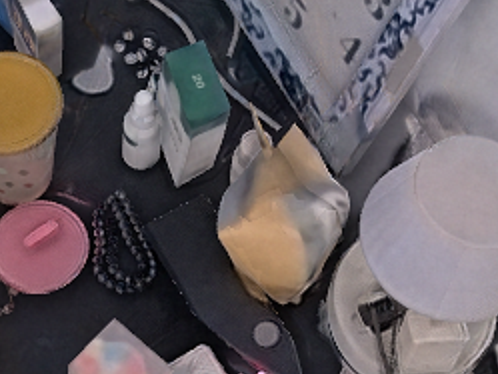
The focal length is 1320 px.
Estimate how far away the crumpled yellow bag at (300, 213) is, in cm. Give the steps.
Real size ≈ 9.6 cm
Opposite edges: (226, 191), (344, 227)
Apparent size = √((344 - 226)² + (227 - 191)²) = 123 px
Distance = focal length · real size / apparent size = 1320 · 9.6 / 123 = 103.0 cm
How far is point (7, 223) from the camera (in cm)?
102.7
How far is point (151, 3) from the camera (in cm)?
117.6
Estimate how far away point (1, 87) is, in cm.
97.7
